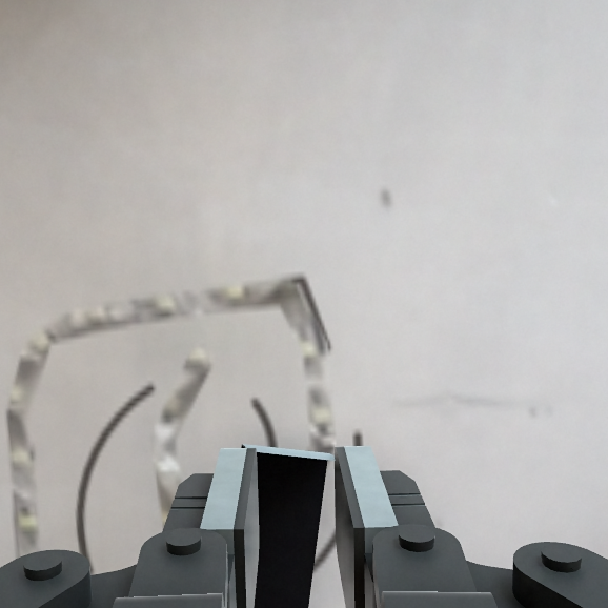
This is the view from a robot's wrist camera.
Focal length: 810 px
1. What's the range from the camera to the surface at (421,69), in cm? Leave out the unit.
19.6
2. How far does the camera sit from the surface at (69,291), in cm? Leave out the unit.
20.2
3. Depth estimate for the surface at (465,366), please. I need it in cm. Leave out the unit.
20.8
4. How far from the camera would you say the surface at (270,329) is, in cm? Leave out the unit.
20.5
